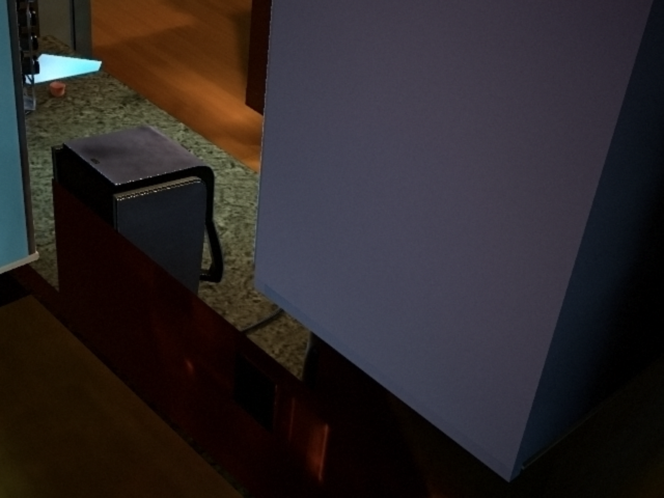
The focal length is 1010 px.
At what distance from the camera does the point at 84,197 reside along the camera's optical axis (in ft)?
5.36

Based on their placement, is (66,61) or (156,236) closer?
(156,236)

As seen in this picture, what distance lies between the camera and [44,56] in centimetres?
270.7

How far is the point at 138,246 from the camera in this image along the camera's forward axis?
1.63 metres

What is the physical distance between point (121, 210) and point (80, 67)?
1.24 metres

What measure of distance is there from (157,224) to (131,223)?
0.05 m

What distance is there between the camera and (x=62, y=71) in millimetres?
2649

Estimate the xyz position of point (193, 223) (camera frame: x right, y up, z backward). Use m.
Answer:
(-0.233, 0.043, -1.693)

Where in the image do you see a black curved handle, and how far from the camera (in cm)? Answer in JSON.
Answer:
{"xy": [216, 270], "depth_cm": 187.6}

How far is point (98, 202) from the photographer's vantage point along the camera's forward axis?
1.60 meters

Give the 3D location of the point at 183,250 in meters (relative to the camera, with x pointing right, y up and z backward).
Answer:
(-0.252, -0.003, -1.709)

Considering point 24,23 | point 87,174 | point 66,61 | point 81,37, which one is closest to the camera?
point 87,174

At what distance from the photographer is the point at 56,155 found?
1.65m

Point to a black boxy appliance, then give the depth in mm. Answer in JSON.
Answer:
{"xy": [167, 190], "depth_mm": 1611}

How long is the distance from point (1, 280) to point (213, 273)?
152.5 centimetres

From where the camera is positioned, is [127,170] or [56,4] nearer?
[127,170]

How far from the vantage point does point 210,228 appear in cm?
181.3

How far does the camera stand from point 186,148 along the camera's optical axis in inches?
67.95

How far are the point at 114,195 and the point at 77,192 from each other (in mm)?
124
